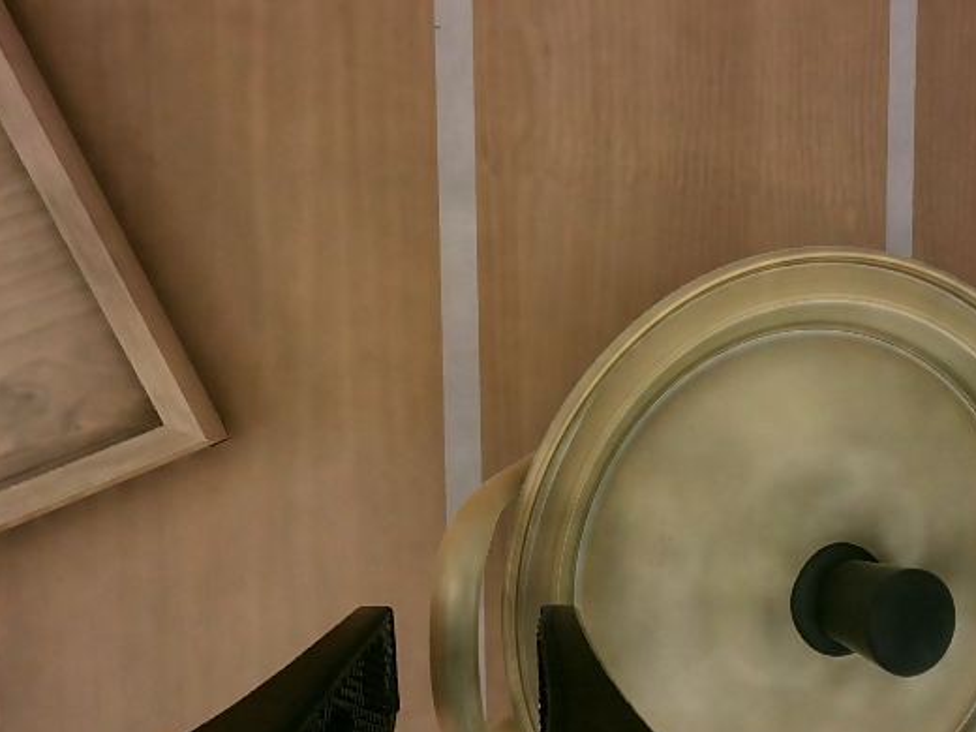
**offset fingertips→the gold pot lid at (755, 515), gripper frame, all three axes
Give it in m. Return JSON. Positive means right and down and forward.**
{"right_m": 0.062, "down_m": -0.010, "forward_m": 0.038}

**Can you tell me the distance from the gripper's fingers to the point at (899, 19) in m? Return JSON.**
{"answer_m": 0.266}

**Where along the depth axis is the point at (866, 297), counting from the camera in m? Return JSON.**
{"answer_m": 0.162}

